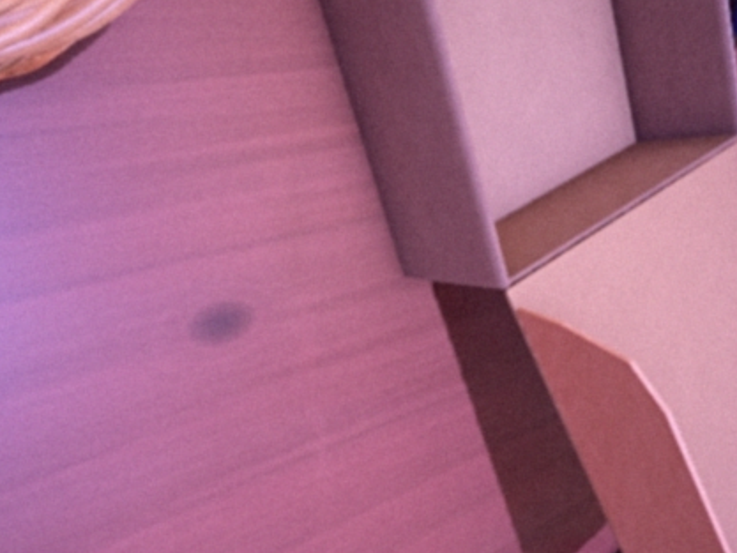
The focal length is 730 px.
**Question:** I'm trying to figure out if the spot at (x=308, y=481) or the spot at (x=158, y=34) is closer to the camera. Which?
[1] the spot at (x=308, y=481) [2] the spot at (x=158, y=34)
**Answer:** [2] the spot at (x=158, y=34)

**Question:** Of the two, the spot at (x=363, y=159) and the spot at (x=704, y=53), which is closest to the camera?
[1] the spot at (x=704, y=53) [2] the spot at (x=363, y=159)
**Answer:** [2] the spot at (x=363, y=159)

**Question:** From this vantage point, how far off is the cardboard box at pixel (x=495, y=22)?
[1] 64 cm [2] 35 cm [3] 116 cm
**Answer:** [2] 35 cm

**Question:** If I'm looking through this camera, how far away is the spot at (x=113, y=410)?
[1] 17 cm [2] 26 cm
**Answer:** [2] 26 cm

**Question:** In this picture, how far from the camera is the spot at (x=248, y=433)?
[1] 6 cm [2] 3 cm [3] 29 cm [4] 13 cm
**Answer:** [3] 29 cm

